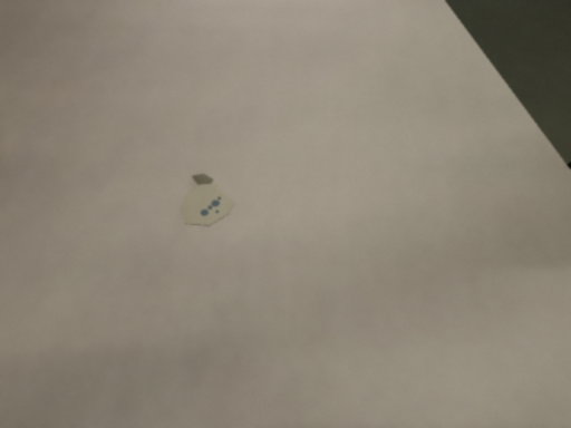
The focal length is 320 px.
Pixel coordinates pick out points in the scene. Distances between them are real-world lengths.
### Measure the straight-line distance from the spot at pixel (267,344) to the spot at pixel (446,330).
8.0 cm

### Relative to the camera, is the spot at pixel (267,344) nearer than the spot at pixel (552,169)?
yes

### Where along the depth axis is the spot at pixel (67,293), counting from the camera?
14.3 cm

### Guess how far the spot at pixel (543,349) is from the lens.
14.1 cm

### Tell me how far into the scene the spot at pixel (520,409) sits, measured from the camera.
12.8 cm

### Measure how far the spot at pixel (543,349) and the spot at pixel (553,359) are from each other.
0.5 cm

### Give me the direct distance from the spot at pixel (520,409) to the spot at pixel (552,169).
14.9 cm

